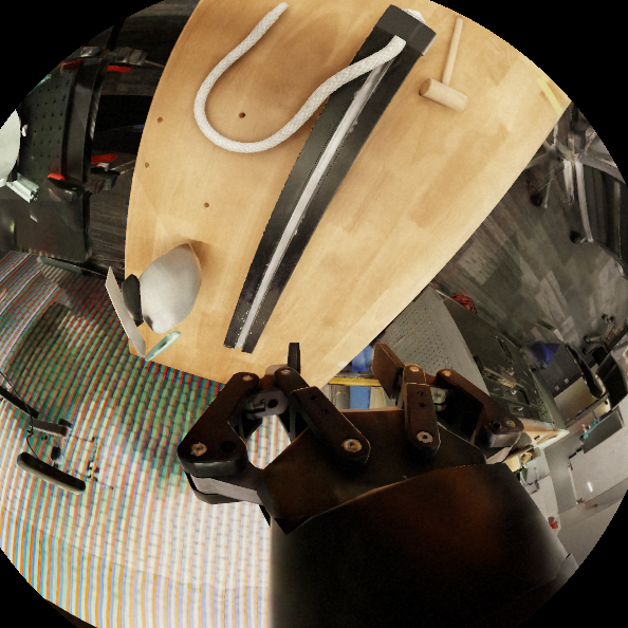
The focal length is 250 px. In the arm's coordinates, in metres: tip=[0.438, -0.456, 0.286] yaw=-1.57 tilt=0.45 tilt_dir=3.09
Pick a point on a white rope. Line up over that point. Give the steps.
White rope: pixel (298, 118)
Going straight down, the gripper lands at: (317, 222)
Gap right in the image ≈ -0.030 m
Gap up in the image ≈ 0.148 m
Image right, in the arm's axes = (cos(yaw), sin(yaw)) = (cos(-1.57), sin(-1.57)) = (0.001, -1.000)
Image up, in the arm's axes = (-sin(yaw), cos(yaw)) = (1.000, 0.001)
Move = gap right × image right + gap up × image up = -0.030 × (0.001, -1.000) + 0.148 × (1.000, 0.001) = (0.148, 0.030) m
New position = tip + move = (0.438, -0.456) + (0.148, 0.030) = (0.586, -0.426) m
Length of the move = √(0.148² + 0.030²) = 0.151 m
Lined up already (within 0.02 m)? 0.151 ≥ 0.02, so no
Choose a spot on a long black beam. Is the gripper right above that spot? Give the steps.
Long black beam: pixel (370, 98)
Going straight down, the gripper lands at: (317, 222)
Gap right in the image ≈ 0.055 m
Gap up in the image ≈ 0.185 m
Image right, in the arm's axes = (cos(yaw), sin(yaw)) = (cos(-1.57), sin(-1.57)) = (0.001, -1.000)
Image up, in the arm's axes = (-sin(yaw), cos(yaw)) = (1.000, 0.001)
Move = gap right × image right + gap up × image up = 0.055 × (0.001, -1.000) + 0.185 × (1.000, 0.001) = (0.185, -0.055) m
New position = tip + move = (0.438, -0.456) + (0.185, -0.055) = (0.623, -0.511) m
Length of the move = √(0.185² + (-0.055)²) = 0.193 m
Lined up (within 0.02 m)? 0.193 ≥ 0.02, so no
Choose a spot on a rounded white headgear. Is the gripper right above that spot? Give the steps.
Rounded white headgear: pixel (171, 277)
Going straight down, the gripper lands at: (317, 222)
Gap right in the image ≈ -0.209 m
Gap up in the image ≈ -0.051 m
Image right, in the arm's axes = (cos(yaw), sin(yaw)) = (cos(-1.57), sin(-1.57)) = (0.001, -1.000)
Image up, in the arm's axes = (-sin(yaw), cos(yaw)) = (1.000, 0.001)
Move = gap right × image right + gap up × image up = -0.209 × (0.001, -1.000) + (-0.051) × (1.000, 0.001) = (-0.051, 0.209) m
New position = tip + move = (0.438, -0.456) + (-0.051, 0.209) = (0.387, -0.247) m
Length of the move = √((-0.051)² + 0.209²) = 0.215 m
Lined up (within 0.02 m)? 0.215 ≥ 0.02, so no
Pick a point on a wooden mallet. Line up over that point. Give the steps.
Wooden mallet: pixel (426, 88)
Going straight down, the gripper lands at: (317, 222)
Gap right in the image ≈ 0.142 m
Gap up in the image ≈ 0.229 m
Image right, in the arm's axes = (cos(yaw), sin(yaw)) = (cos(-1.57), sin(-1.57)) = (0.001, -1.000)
Image up, in the arm's axes = (-sin(yaw), cos(yaw)) = (1.000, 0.001)
Move = gap right × image right + gap up × image up = 0.142 × (0.001, -1.000) + 0.229 × (1.000, 0.001) = (0.229, -0.142) m
New position = tip + move = (0.438, -0.456) + (0.229, -0.142) = (0.667, -0.598) m
Length of the move = √(0.229² + (-0.142)²) = 0.269 m
Lined up already (within 0.02 m)? 0.269 ≥ 0.02, so no
